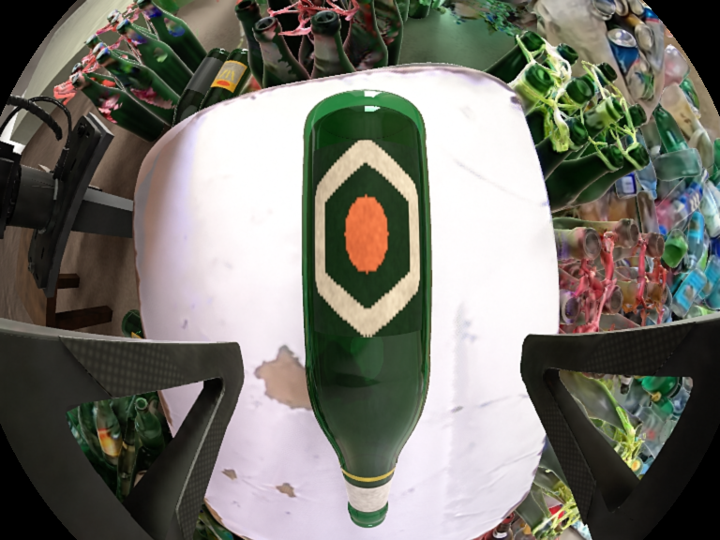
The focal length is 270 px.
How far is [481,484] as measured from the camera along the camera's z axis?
0.169m

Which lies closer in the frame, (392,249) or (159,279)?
(392,249)

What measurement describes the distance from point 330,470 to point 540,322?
197 mm

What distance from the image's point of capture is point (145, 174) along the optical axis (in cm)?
17.1

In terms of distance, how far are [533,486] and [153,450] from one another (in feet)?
2.401

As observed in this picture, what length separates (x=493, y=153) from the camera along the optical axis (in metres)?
0.167

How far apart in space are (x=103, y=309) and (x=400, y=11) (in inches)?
37.37

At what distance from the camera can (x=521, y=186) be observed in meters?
0.167

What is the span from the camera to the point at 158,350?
40 mm

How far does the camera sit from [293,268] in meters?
0.170

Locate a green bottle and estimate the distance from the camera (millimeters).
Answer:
(387, 272), 105 millimeters

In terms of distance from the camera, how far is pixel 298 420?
0.171 meters

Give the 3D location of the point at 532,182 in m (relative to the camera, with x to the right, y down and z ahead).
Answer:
(0.129, -0.066, 0.167)

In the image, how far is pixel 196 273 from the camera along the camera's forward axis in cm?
17.1

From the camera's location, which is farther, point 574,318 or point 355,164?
point 574,318

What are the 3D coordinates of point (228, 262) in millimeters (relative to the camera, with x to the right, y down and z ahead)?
(-91, -5, 170)

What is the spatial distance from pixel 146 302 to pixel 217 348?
0.578 ft
